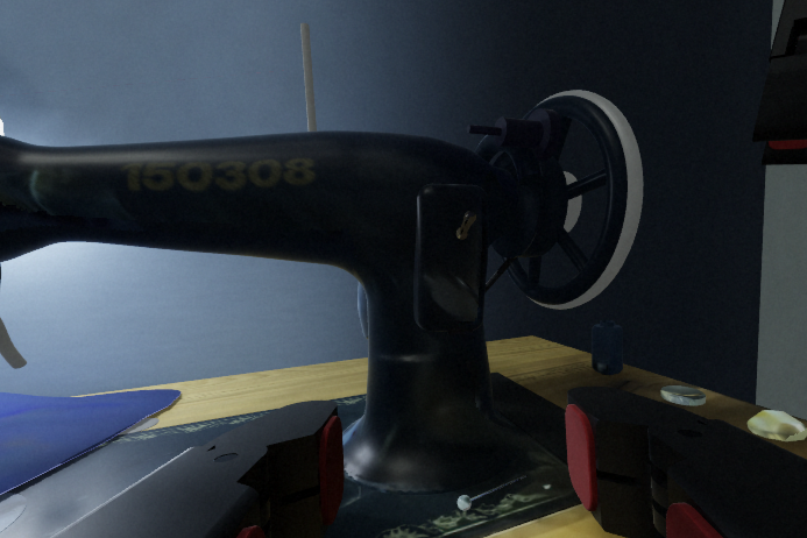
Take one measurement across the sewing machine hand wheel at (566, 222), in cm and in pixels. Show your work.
True span ≈ 13.2 cm
Endpoints: (565, 308), (569, 90)
Apparent span = √((569 − 565)² + (308 − 90)²) = 218 px
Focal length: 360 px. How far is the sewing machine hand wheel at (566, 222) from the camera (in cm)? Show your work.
Distance = focal length × true span / apparent span = 360 × 13.2 / 218 = 21.8 cm
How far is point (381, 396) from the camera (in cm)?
19.8
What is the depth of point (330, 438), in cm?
13.2
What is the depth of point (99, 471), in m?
0.204
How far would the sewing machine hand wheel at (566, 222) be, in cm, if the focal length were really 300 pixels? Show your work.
Distance = focal length × true span / apparent span = 300 × 13.2 / 218 = 18.2 cm
